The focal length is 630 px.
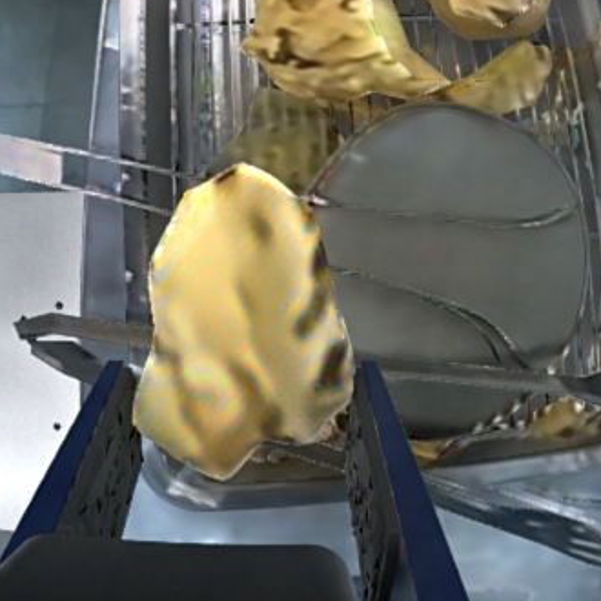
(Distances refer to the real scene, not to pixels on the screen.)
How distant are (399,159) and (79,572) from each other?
0.910 ft

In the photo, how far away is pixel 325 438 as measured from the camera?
13.57 inches

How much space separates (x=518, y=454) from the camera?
12.29 inches

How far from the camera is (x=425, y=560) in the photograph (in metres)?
0.081

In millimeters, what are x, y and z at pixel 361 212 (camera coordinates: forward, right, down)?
(290, 29, -41)

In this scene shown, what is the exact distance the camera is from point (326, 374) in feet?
0.409

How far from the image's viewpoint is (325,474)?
1.018 ft

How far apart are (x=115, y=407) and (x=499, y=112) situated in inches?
11.48

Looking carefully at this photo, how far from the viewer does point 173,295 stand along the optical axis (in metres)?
0.126

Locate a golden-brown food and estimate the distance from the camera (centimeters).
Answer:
(277,356), 12.3 centimeters

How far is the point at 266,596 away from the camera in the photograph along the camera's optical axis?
0.106 feet

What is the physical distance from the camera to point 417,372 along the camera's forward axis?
0.857 ft

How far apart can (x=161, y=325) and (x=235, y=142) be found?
217 millimetres

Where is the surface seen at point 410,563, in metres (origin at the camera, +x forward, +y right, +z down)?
(0.080, 0.015, 0.036)
